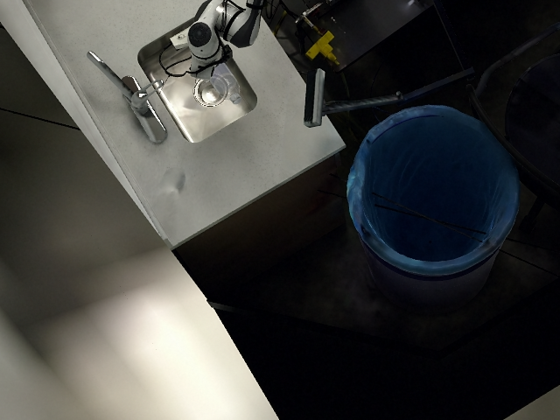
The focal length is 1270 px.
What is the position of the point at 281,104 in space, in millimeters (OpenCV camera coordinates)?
(4, -331, 3997)

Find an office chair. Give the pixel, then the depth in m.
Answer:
(540,123), 4.308 m

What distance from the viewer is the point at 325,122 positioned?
3967 millimetres

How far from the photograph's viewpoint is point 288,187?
404.3 cm

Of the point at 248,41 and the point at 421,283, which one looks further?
the point at 421,283

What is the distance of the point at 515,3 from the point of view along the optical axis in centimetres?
494.1

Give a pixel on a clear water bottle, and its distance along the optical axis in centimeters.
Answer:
[219, 80], 386.4 centimeters

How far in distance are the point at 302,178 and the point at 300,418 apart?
100.8 cm

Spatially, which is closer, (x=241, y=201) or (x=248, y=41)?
(x=248, y=41)

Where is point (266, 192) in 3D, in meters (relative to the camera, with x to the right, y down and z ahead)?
(-0.042, -0.055, 3.929)

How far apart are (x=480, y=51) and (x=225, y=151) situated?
1.392 m

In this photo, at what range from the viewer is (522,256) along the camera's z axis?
4.665 metres

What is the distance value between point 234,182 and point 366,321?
3.218 ft

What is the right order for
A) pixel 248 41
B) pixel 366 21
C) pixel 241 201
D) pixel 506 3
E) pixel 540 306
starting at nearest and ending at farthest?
pixel 248 41, pixel 241 201, pixel 366 21, pixel 540 306, pixel 506 3

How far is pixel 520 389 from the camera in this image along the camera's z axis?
453.4cm

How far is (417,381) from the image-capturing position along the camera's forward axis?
4.578m

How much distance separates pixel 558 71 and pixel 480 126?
54.0cm

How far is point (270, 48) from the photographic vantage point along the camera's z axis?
4053mm

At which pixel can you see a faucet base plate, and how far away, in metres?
(150, 127), 4.003 metres

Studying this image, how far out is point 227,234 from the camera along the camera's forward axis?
4.114 m
